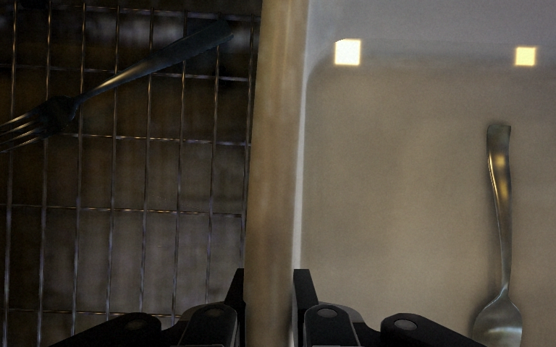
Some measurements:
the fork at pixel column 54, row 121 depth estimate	27 centimeters
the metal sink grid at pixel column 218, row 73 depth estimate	28 centimeters
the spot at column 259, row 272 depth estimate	10 centimeters
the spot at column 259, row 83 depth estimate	10 centimeters
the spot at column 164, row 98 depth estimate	30 centimeters
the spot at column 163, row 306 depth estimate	31 centimeters
